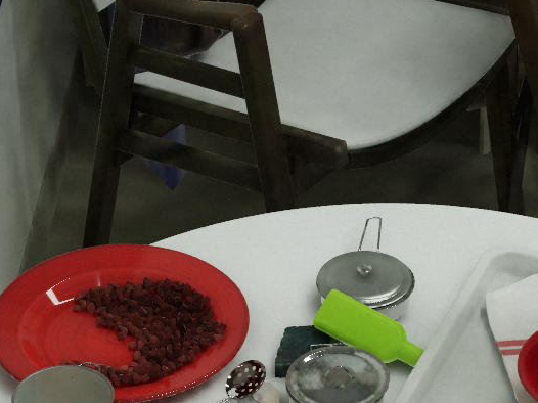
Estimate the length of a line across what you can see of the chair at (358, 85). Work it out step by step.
True size ≈ 62.3 cm
Edges: (101, 108), (509, 73)
Size in pixels = sqrt((509 - 101)^2 + (108 - 73)^2) = 409 px
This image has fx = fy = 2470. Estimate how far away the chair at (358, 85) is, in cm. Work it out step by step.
Depth = focal length * true size / size in pixels = 2470 * 62.3 / 409 = 376.2 cm
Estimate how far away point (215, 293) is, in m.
2.516
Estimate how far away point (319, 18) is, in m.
3.649
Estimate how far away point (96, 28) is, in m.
3.465
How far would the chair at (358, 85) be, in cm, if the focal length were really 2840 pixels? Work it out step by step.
Depth = focal length * true size / size in pixels = 2840 * 62.3 / 409 = 432.6 cm
